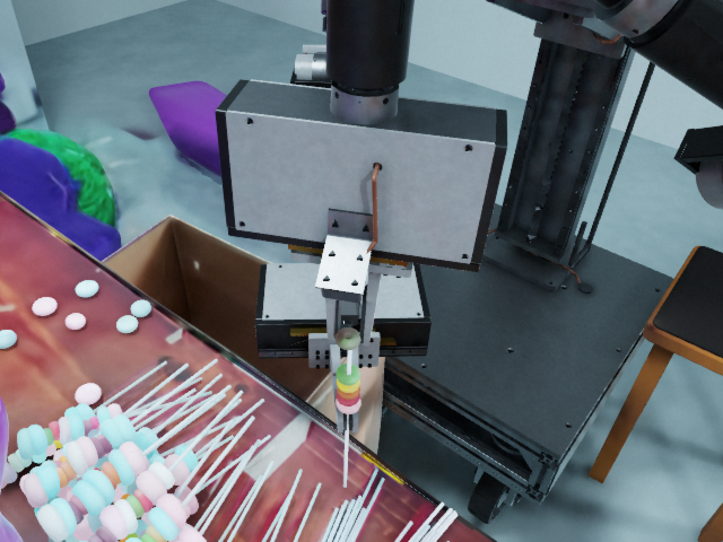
**Question:** How far does the candy skewer at (x=160, y=477) sit from the stool at (x=713, y=288)?
a. 386 cm
b. 198 cm
c. 101 cm
**Answer:** c

**Question:** How much distance separates the camera from the spot at (x=574, y=334)?
a. 113 cm
b. 75 cm
c. 169 cm
**Answer:** a

**Question:** Say the depth of the stool at (x=713, y=288).
a. 27 cm
b. 55 cm
c. 228 cm
d. 112 cm
**Answer:** d

**Question:** The spot at (x=241, y=111) or the candy skewer at (x=160, y=477), which one's closer?
a. the candy skewer at (x=160, y=477)
b. the spot at (x=241, y=111)
**Answer:** b

**Question:** Report the depth value at the spot at (x=40, y=141).
a. 196 cm
b. 113 cm
**Answer:** a

**Question:** Find the depth of the spot at (x=608, y=350).
a. 72 cm
b. 110 cm
c. 47 cm
d. 31 cm
**Answer:** b

